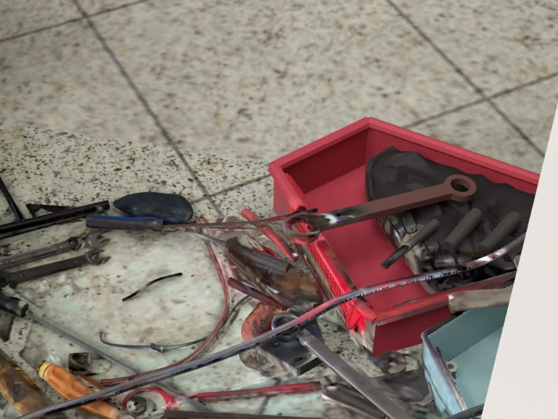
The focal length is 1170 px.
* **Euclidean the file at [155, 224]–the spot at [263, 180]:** 0.15 metres
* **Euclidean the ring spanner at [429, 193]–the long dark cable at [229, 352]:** 0.30 metres
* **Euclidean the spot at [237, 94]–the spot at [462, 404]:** 0.59 metres
